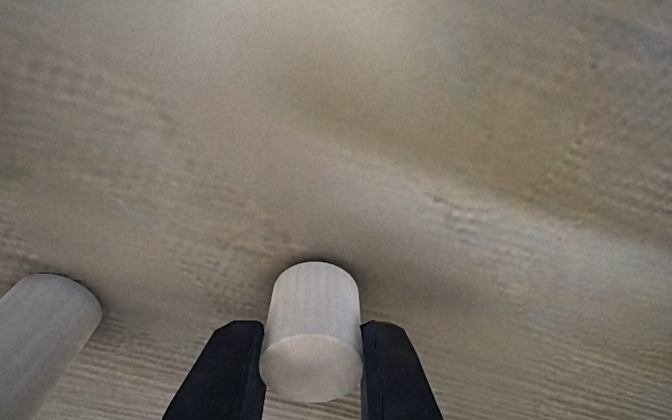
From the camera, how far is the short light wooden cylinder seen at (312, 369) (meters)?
I'd say 0.104 m.
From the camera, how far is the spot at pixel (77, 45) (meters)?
I'd say 0.093 m.
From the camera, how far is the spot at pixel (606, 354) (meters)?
I'd say 0.153 m.
